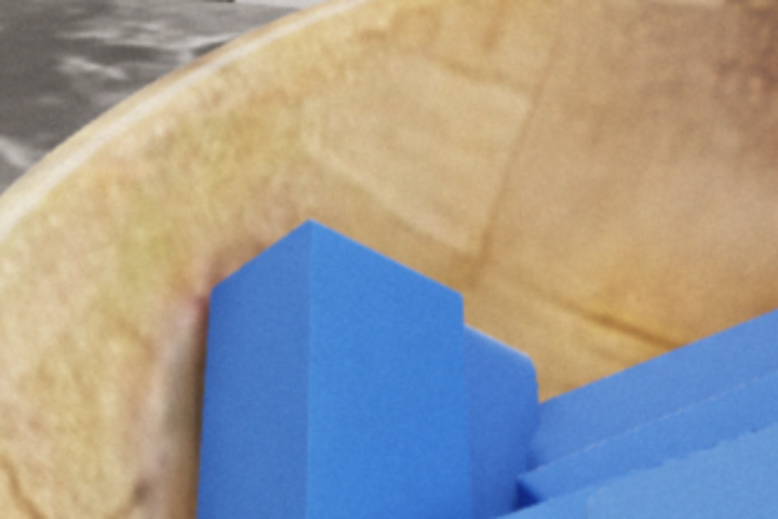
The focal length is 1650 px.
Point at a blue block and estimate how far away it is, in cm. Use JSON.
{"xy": [297, 440], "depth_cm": 27.7}
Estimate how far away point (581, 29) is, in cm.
37.2
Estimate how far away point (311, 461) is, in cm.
27.3
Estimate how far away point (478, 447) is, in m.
0.302
